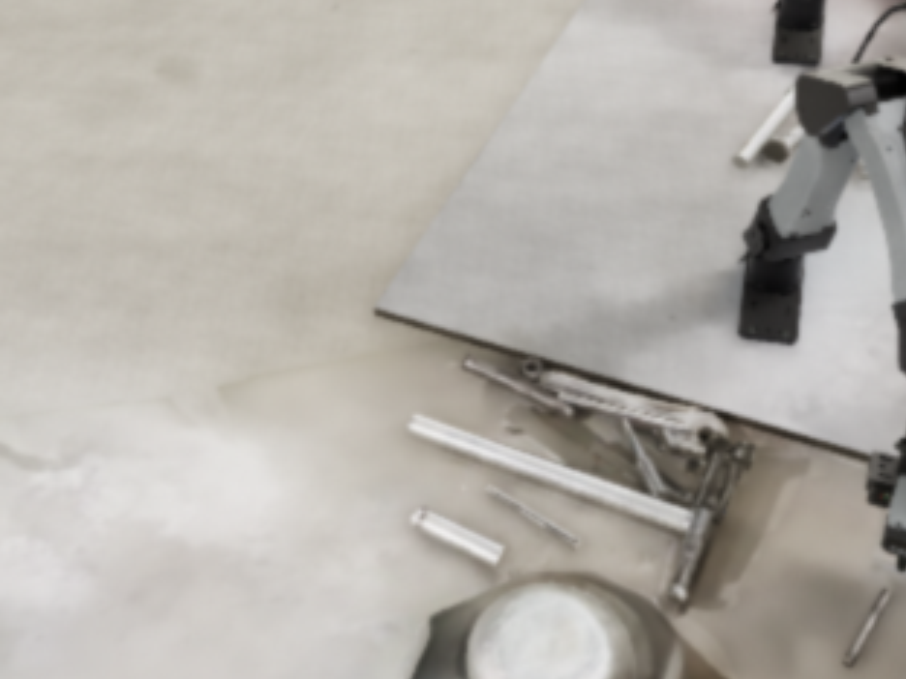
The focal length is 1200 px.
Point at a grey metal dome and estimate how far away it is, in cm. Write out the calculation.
Location: (550, 668)
Opposite edges: (467, 664), (635, 664)
Apparent span = 635 - 467 = 168 px
Physical span ≈ 16.5 cm
Distance = focal length × physical span / apparent span = 1200 × 16.5 / 168 = 117.9 cm
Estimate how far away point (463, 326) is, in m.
1.53
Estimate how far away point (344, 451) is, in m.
1.45
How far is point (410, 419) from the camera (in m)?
1.44
